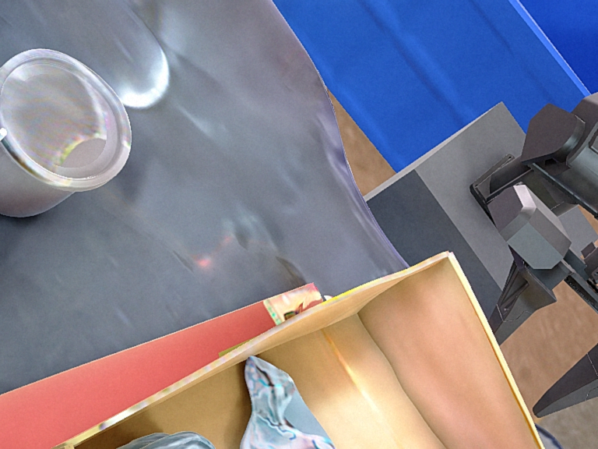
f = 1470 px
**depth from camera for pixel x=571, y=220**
121.8 cm from the camera.

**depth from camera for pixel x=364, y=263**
104.5 cm from the camera.

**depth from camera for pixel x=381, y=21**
207.5 cm from the camera.

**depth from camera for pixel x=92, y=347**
88.5 cm from the camera.

